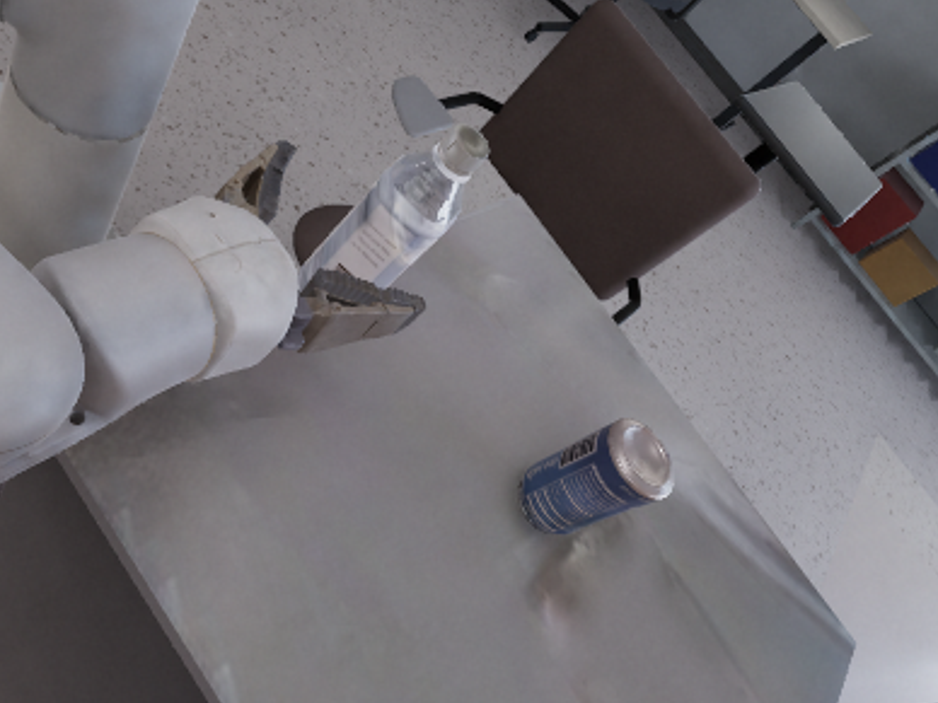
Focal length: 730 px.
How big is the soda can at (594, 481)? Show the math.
Physical size ≈ 13.1 cm
Edges: (525, 516), (664, 447)
Apparent size = √((664 − 525)² + (516 − 447)²) = 155 px
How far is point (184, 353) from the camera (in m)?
0.349
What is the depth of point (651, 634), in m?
0.642
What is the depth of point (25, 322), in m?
0.266
